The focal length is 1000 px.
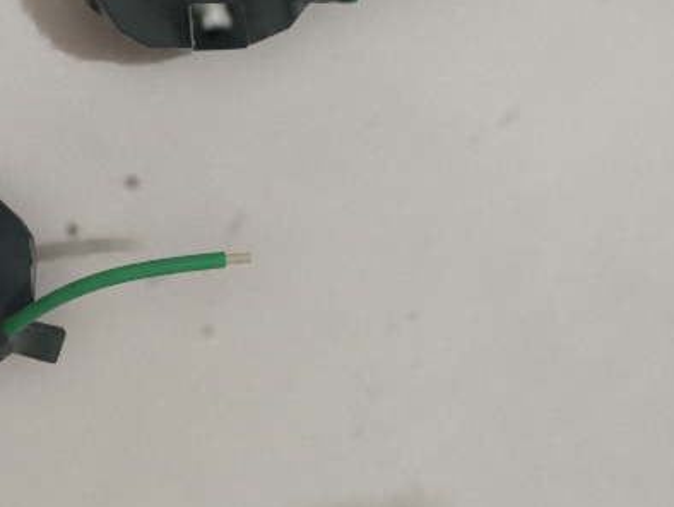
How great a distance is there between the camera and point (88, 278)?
0.479ft

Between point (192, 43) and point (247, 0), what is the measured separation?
0.01m

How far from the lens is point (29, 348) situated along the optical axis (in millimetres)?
159

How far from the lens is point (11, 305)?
161mm

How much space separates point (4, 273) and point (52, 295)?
0.02 meters

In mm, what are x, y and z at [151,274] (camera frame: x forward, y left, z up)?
(146, 27, -3)

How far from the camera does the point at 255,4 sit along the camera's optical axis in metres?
0.16

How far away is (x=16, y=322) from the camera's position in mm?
155

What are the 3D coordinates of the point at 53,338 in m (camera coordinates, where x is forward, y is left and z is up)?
(0.159, 0.045, -0.013)

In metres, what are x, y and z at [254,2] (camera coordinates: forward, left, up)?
(0.158, 0.013, 0.040)

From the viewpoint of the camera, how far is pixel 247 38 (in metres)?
0.16

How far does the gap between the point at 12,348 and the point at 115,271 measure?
0.03m

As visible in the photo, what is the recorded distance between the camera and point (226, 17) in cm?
15.4

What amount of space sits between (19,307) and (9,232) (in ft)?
0.04

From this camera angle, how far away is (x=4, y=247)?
0.524 ft

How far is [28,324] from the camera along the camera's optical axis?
156mm
